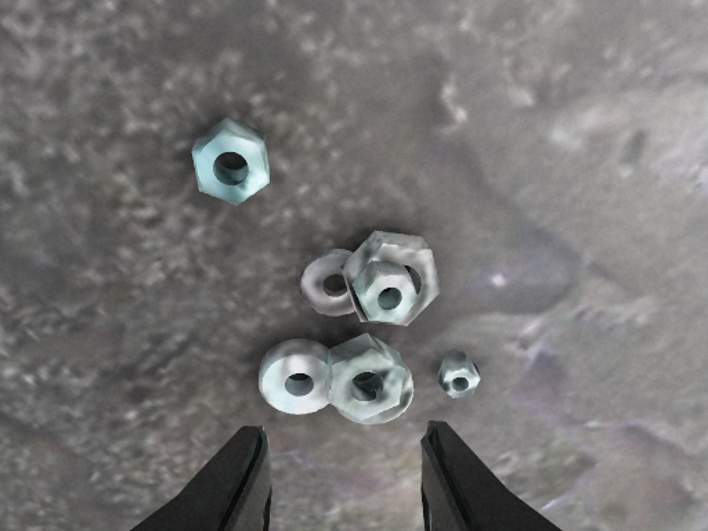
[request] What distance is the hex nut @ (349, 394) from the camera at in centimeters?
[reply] 19 cm.
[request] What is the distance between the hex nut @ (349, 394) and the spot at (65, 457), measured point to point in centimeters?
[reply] 9 cm.
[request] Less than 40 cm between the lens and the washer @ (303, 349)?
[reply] Yes.
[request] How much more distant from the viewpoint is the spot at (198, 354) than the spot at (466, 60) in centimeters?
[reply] 3 cm.
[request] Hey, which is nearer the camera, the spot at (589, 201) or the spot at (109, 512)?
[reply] The spot at (589, 201).
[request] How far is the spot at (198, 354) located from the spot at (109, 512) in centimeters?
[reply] 7 cm.
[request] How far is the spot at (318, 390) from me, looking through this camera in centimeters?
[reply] 20 cm.
